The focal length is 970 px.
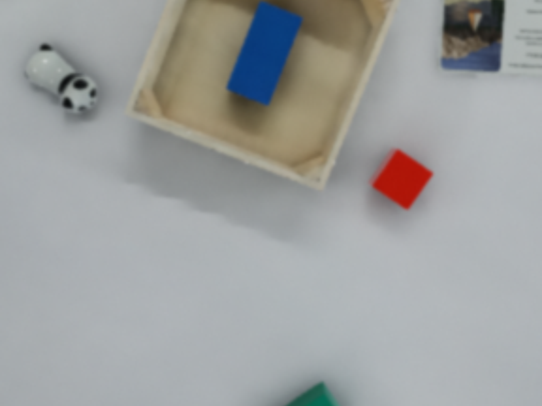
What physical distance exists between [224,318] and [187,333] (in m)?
0.03

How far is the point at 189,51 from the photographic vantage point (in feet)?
2.11

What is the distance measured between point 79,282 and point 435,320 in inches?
9.66

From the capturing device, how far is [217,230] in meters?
0.66

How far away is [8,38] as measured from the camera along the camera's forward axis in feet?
2.12

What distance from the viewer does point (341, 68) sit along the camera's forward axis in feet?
2.12

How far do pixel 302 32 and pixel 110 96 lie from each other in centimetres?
13.6

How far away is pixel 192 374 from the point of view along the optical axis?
26.39 inches

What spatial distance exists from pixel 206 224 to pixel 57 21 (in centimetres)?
17.0

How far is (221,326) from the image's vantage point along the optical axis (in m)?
0.67

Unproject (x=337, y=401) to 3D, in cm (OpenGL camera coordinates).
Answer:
(4.6, -13.7, -67.3)

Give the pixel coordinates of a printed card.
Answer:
[533,27]

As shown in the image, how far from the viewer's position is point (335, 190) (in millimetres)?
659

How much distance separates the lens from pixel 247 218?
2.166 feet

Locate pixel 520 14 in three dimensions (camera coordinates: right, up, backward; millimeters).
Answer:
(165, 125, -646)
